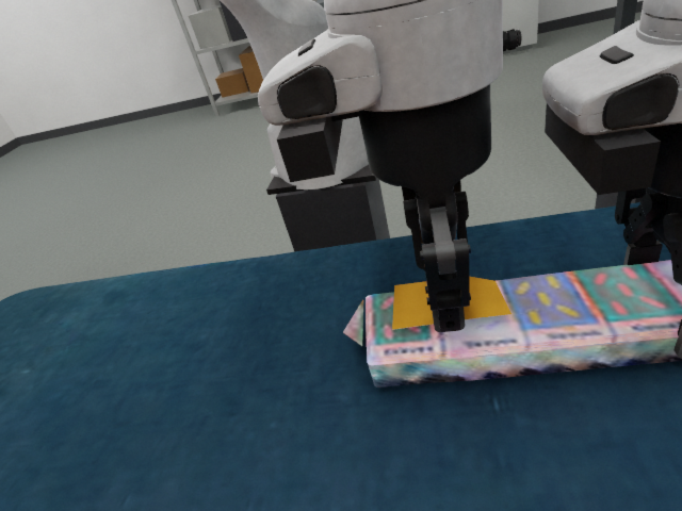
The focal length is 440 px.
Would you say pixel (325, 266) sits under 33 cm away from the camera?
No
Distance to pixel (223, 365) exceeds distance to pixel (591, 83) by how much? Use centimeters.
18.3 cm
Pixel (294, 355) vs pixel (567, 438): how much deeper into the scene is the first? Use centimeters.
11.1 cm
